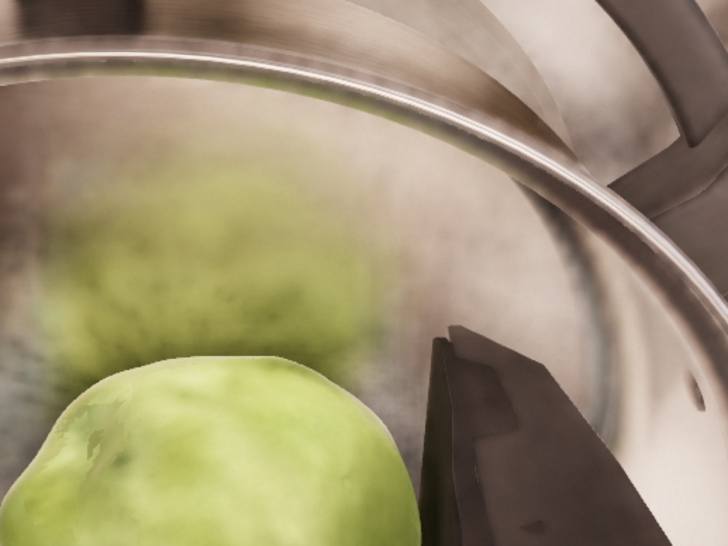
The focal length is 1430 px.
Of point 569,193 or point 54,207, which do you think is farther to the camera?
point 54,207

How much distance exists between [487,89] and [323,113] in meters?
0.016

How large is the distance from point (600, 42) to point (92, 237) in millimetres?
51

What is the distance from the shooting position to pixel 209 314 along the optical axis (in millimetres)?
126

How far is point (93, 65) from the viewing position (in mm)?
84

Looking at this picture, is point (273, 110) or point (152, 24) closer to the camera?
point (152, 24)

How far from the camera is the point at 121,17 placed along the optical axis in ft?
0.307

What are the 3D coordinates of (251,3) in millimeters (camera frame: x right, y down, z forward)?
(-8, -19, 100)

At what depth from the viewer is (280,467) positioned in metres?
0.103

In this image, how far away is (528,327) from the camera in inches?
5.09

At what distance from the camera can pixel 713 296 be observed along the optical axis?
9.2 centimetres

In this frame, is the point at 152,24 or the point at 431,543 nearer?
the point at 152,24

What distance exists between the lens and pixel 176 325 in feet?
0.415

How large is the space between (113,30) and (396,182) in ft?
0.117

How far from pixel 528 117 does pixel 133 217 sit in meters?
0.035

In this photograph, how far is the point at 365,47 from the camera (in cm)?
9.8

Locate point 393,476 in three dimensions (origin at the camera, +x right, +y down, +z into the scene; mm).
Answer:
(2, 16, 110)
